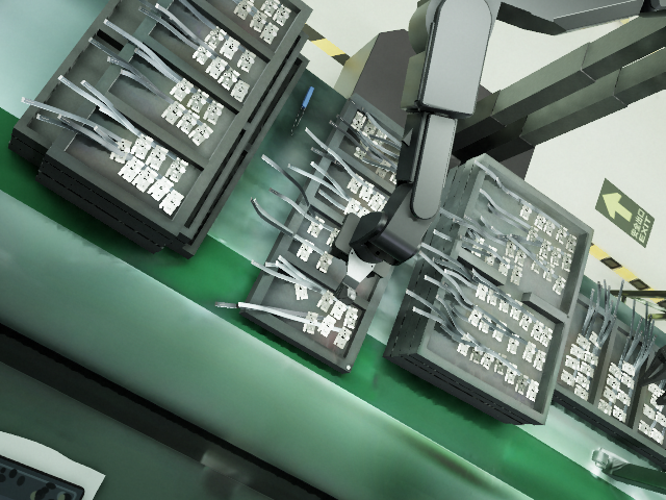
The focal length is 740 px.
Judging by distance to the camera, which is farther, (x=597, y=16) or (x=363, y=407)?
(x=363, y=407)

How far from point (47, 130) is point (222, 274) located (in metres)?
0.357

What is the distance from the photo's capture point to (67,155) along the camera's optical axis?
3.372 ft

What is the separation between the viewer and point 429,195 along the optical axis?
105.3cm

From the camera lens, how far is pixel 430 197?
3.457ft

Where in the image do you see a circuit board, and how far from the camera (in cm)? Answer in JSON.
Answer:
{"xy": [324, 302], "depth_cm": 129.9}

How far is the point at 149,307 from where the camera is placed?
1178mm

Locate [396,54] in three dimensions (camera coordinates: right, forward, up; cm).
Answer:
(18.2, 208.5, 55.4)

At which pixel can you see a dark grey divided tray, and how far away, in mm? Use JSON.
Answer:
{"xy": [639, 443], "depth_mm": 1539}

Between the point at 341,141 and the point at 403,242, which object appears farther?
the point at 341,141

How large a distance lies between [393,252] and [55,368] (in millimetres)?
543

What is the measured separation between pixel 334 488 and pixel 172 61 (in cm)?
75.5

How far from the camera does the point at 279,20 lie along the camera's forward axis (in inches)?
49.28

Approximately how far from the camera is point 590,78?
1.501m

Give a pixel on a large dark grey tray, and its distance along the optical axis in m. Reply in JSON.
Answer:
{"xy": [409, 338], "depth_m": 1.302}

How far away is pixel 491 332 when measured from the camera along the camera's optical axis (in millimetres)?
1370

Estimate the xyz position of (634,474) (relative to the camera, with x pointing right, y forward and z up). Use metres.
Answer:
(0.605, 1.476, -0.450)

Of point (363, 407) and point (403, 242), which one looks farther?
point (363, 407)

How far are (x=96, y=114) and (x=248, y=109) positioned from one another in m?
0.235

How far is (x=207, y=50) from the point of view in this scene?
117.6 centimetres
